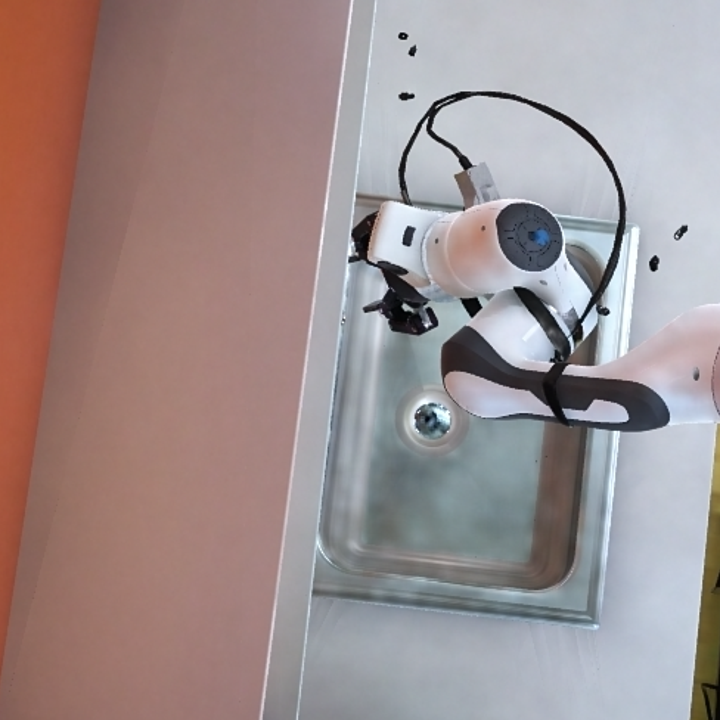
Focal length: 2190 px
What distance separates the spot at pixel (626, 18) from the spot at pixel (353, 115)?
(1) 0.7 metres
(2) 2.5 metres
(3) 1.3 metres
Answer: (1)
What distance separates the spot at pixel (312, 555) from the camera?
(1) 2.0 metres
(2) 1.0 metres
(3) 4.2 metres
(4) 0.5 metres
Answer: (1)
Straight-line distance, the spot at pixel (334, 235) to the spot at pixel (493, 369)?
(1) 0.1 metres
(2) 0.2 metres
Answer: (2)
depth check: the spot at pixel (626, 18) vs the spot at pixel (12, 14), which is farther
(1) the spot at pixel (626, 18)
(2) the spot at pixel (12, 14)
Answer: (1)
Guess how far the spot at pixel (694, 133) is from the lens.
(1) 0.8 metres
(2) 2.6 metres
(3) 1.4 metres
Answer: (2)
